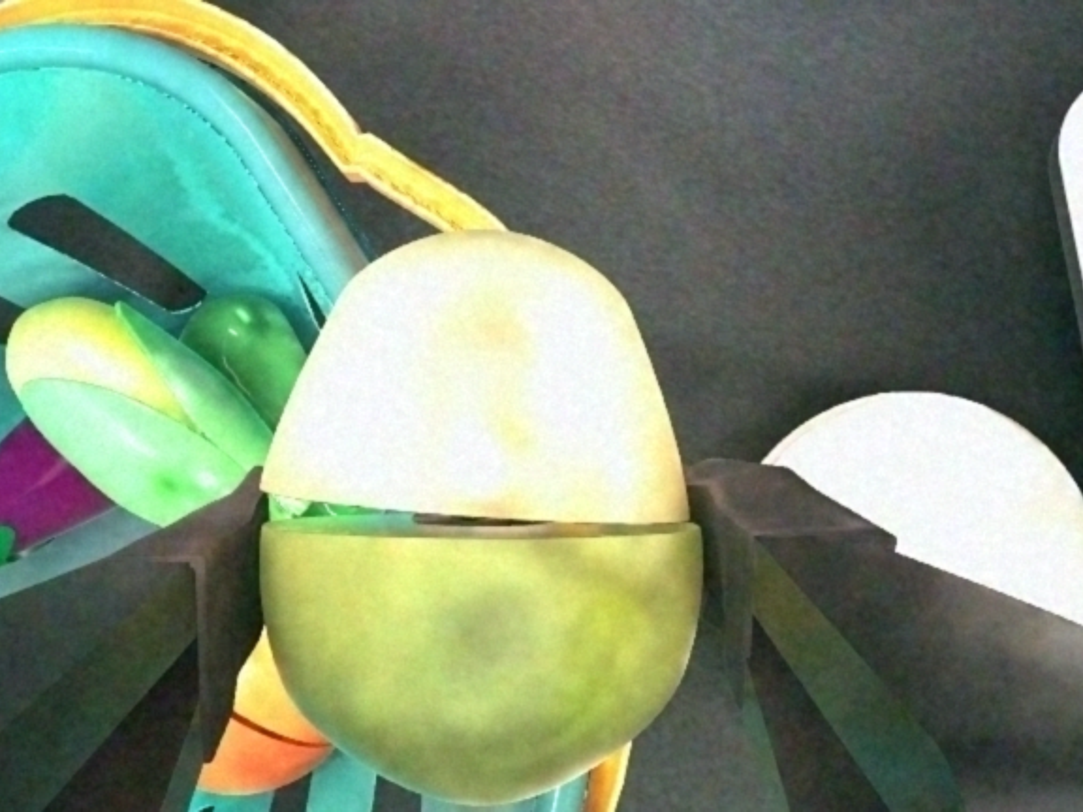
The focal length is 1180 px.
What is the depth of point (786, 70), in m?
0.32
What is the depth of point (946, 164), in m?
0.32
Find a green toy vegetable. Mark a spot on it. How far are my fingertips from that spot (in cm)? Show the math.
Where the fingertips would meet: at (478, 499), depth ≈ 14.5 cm
Green toy vegetable: at (128, 391), depth ≈ 26.1 cm
Forward = object depth − fingertip depth = 26.1 − 14.5 = 11.6 cm
Right of the fingertips ≈ -8.3 cm
Down from the fingertips ≈ -1.5 cm
Total distance = √(forward² + right² + down²) = √(11.6² + (-8.3)² + (-1.5)²) = 14.3 cm
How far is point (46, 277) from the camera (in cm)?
26.7
